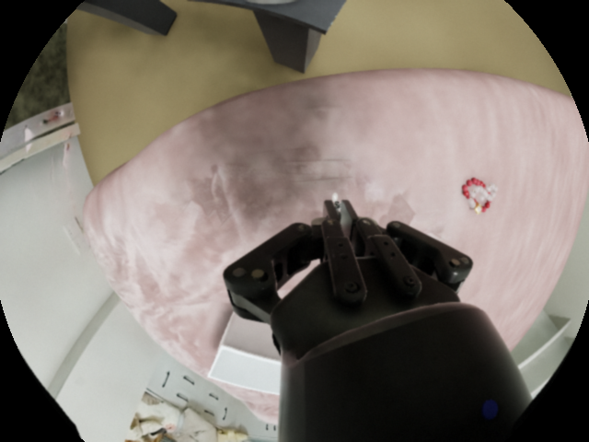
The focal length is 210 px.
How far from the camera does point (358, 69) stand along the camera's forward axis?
0.594 m

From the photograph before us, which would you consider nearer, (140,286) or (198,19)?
(140,286)

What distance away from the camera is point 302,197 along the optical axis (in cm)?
24.7

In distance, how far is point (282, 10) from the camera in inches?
6.03

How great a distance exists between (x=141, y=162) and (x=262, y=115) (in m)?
0.180

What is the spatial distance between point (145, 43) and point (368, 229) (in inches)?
43.11

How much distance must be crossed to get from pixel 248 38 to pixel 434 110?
716mm

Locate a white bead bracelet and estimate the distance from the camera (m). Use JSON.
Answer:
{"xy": [471, 202], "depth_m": 0.227}

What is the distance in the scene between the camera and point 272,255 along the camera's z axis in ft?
0.319

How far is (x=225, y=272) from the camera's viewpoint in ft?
0.280

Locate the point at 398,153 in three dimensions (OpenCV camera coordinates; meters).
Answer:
(0.124, -0.081, 0.222)

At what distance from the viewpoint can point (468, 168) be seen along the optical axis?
0.224 meters

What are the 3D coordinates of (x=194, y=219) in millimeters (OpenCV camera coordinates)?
(-128, -2, 248)

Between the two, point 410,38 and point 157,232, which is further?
point 410,38

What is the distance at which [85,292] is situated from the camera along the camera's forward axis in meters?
0.621

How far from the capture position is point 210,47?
0.552 meters

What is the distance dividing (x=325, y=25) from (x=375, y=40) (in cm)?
64.0

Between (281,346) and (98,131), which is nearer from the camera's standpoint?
(281,346)
